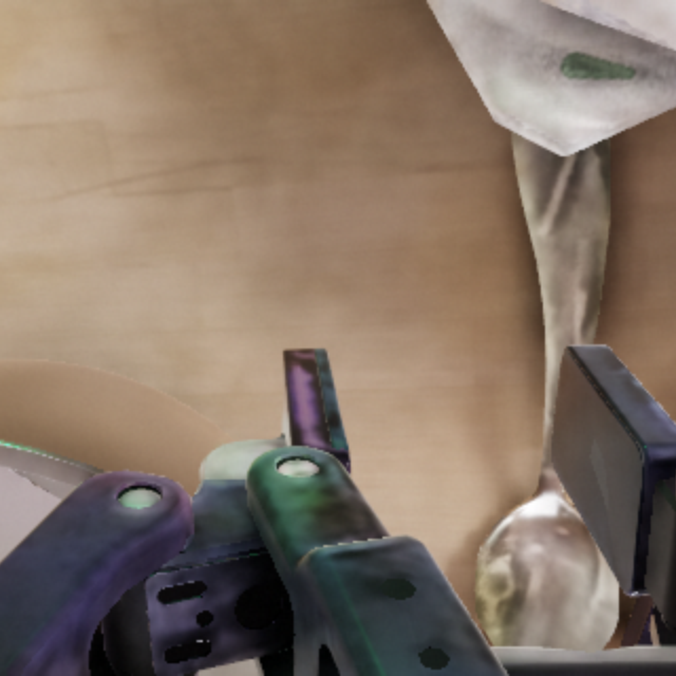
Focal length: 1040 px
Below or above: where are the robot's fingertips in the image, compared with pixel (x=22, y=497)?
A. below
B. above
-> B
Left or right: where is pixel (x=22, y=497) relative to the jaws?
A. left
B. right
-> A
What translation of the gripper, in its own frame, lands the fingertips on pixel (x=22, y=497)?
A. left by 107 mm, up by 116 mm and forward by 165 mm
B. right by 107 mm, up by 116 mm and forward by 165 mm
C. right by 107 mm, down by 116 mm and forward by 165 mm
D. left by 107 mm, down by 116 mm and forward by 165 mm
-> D
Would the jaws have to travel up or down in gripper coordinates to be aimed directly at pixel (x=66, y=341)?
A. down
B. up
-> A
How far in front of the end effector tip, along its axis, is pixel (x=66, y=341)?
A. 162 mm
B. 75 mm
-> A
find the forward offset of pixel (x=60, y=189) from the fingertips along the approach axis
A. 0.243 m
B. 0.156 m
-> B
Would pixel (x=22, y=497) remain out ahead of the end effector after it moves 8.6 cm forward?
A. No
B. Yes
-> B
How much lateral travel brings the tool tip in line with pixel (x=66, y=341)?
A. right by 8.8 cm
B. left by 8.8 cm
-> B
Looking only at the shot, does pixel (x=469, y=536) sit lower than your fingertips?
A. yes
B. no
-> A
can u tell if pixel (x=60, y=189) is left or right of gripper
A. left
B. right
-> A
